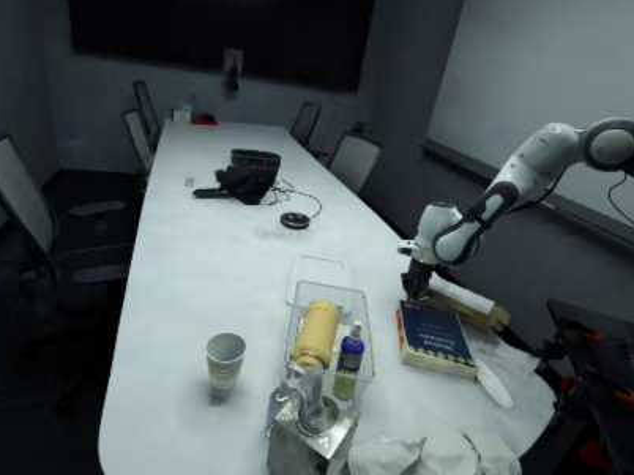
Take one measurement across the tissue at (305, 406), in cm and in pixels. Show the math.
Physical size ≈ 9.2 cm
Endpoints: (304, 372), (307, 430)
Apparent size = sqrt((307 - 304)^2 + (430 - 372)^2) = 58 px
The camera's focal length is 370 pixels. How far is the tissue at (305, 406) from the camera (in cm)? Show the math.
Distance from the camera = focal length * physical size / apparent size = 370 * 9.2 / 58 = 58.7 cm
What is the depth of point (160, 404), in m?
0.751
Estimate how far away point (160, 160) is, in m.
2.212
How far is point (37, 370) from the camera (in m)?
1.597
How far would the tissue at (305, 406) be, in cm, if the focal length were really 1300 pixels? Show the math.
Distance from the camera = focal length * physical size / apparent size = 1300 * 9.2 / 58 = 206.2 cm
